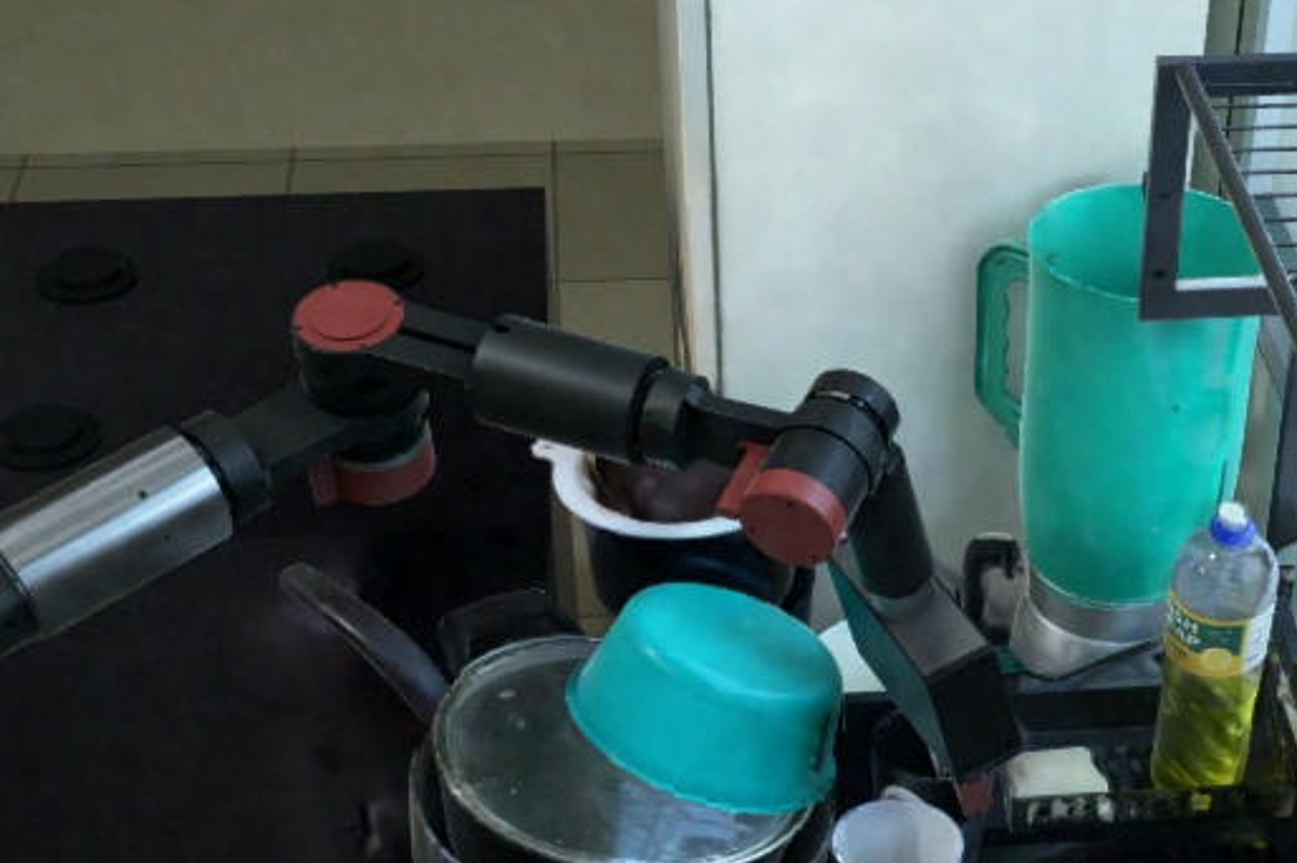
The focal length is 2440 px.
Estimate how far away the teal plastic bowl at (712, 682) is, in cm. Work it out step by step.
Real span ≈ 15.2 cm
Edge pixels: (593, 656), (834, 736)
Span in the image = √((834 − 593)² + (736 − 656)²) = 254 px
Depth = focal length × real span / span in the image = 2440 × 15.2 / 254 = 146.0 cm
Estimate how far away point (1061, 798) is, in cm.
149.5
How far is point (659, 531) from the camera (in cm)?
151.1
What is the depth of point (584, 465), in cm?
157.4
